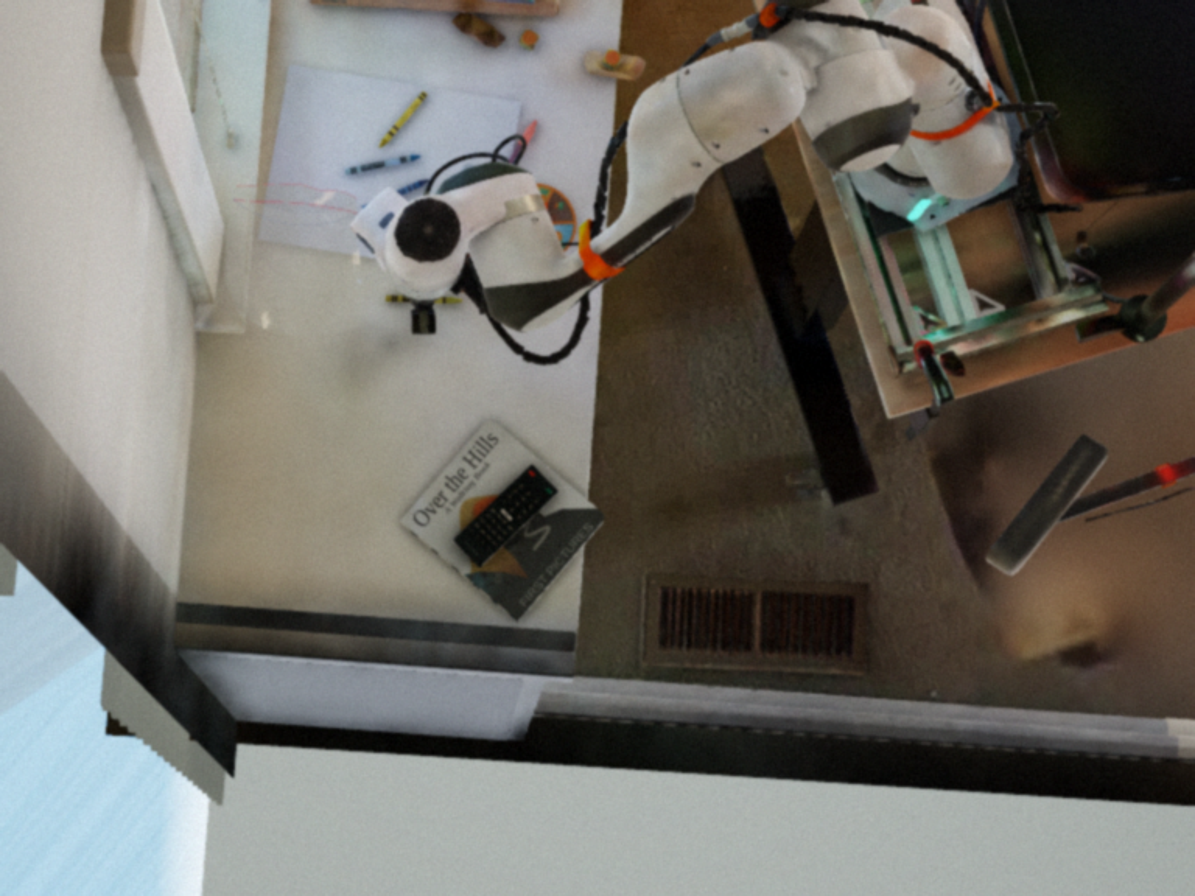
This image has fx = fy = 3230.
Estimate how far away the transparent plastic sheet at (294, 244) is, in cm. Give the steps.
Real size ≈ 17.7 cm
Edge pixels: (294, 183), (294, 335)
Size in pixels = 335 − 183 = 152 px
Distance from the camera = focal length × real size ÷ size in pixels = 3230 × 17.7 ÷ 152 = 376.1 cm
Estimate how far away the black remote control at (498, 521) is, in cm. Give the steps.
Real size ≈ 12.9 cm
Edge pixels: (465, 554), (545, 477)
Size in pixels = √((545 − 465)² + (554 − 477)²) = 111 px
Distance from the camera = focal length × real size ÷ size in pixels = 3230 × 12.9 ÷ 111 = 375.4 cm
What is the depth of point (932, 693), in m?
4.85
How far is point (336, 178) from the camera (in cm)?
382.8
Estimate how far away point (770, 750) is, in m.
4.83
